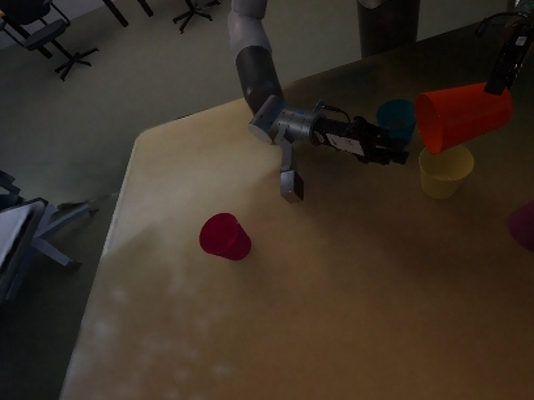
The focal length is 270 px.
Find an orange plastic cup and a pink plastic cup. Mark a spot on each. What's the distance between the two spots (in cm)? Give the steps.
Orange plastic cup: pixel (443, 127), depth ≈ 30.1 cm
Pink plastic cup: pixel (223, 235), depth ≈ 54.5 cm
Offset across the image ≈ 36.0 cm
Depth offset = 54.5 − 30.1 = 24.4 cm
Total distance = √(offset across the image² + depth offset²) = √(36.0² + 24.4²) = 43.5 cm
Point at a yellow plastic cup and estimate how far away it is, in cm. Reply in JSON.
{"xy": [440, 169], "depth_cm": 50.3}
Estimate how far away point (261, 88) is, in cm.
53.4
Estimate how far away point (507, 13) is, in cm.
34.0
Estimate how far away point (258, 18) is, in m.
0.653
